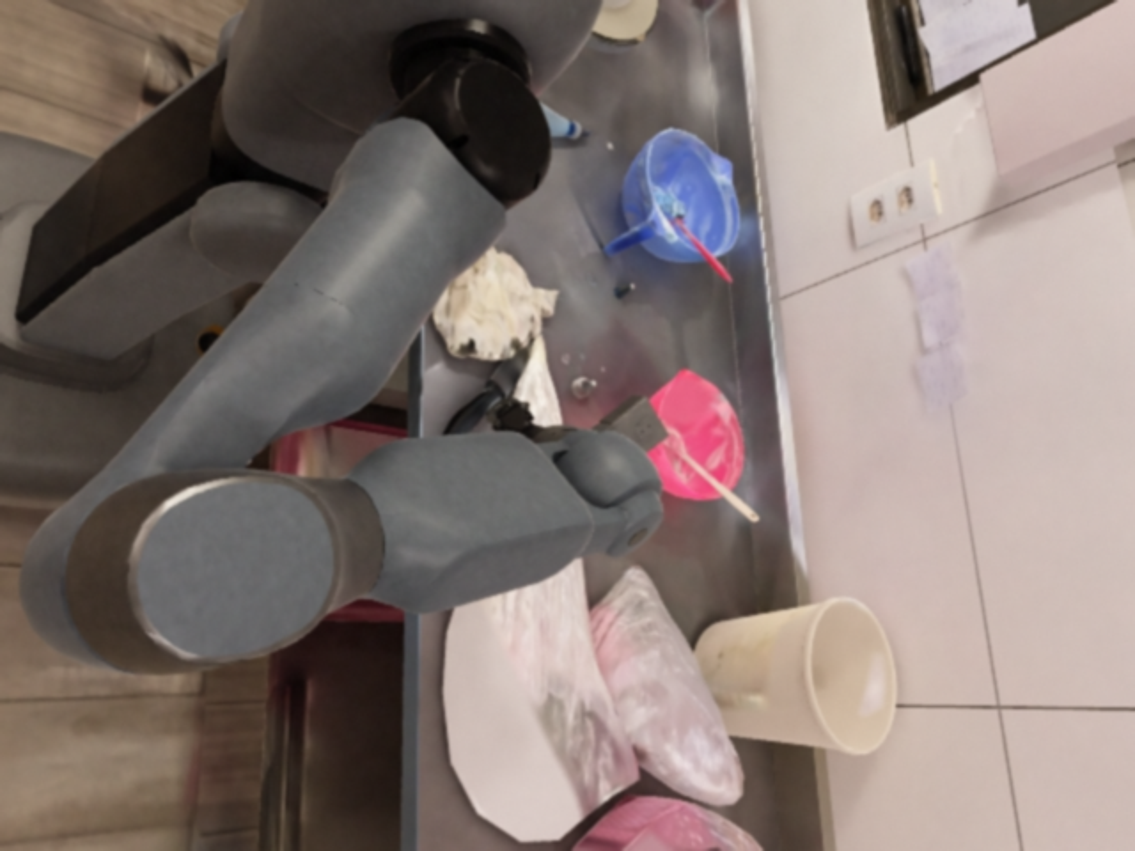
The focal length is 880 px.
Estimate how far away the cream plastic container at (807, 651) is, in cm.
103.1
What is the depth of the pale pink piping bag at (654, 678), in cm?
104.1
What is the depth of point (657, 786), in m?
1.093
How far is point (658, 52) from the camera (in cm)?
146.7
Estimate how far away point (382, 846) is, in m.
1.405
